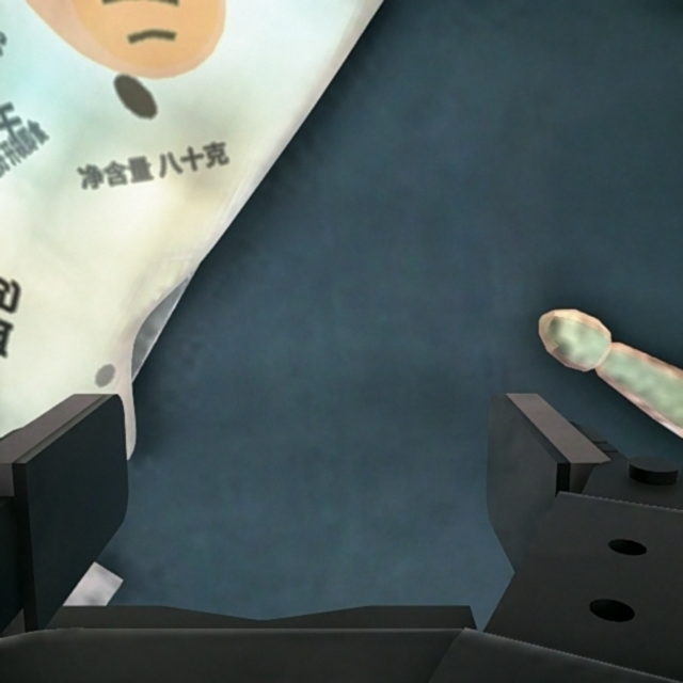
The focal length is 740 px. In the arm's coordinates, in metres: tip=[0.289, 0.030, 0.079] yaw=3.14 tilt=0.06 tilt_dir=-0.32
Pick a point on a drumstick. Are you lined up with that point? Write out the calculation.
Drumstick: at (566, 333)
Spot straight below the gripper: (336, 366)
Gap right in the image ~ 0.057 m
Gap up in the image ~ 0.011 m
Image right, in the arm's axes = (cos(yaw), sin(yaw)) = (cos(3.14), sin(3.14)) = (-1.000, 0.002)
Image up, in the arm's axes = (-sin(yaw), cos(yaw)) = (-0.002, -1.000)
Move = gap right * image right + gap up * image up = 0.057 * (-1.000, 0.002) + 0.011 * (-0.002, -1.000) = (-0.057, -0.011) m
New position = tip + move = (0.289, 0.030) + (-0.057, -0.011) = (0.232, 0.019) m
Distance to move = sqrt((-0.057)**2 + (-0.011)**2) = 0.058 m
Lined up (within 0.02 m)? 0.058 >= 0.02, so no
